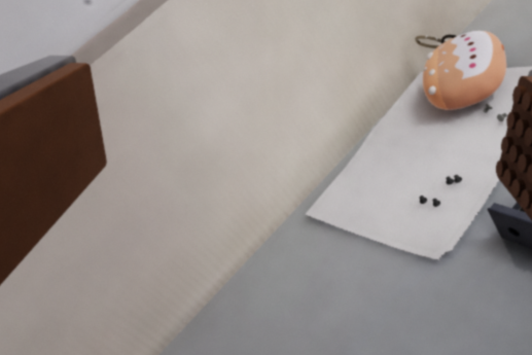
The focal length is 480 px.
teleop here, will the orange earphone case @ column 476, row 78 fit between the pads at 4 inches open? (Y/N) Answer: Y.
